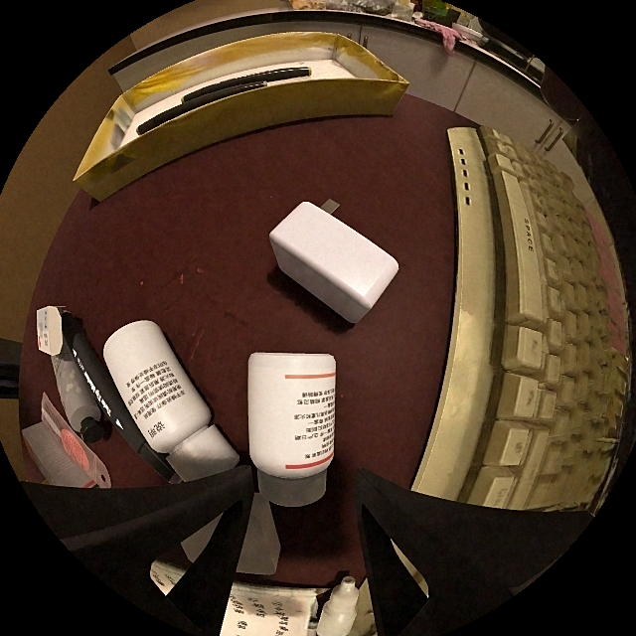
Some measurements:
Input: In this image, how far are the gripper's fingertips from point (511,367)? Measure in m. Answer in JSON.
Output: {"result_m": 0.105}
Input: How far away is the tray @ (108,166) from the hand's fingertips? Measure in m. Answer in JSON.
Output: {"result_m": 0.249}
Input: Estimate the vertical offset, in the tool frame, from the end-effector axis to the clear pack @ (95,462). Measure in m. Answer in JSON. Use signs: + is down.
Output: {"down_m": 0.039}
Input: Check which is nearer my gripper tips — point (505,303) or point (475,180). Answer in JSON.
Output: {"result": "point (505,303)"}
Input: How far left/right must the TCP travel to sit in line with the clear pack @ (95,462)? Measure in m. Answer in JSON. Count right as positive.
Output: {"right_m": -0.150}
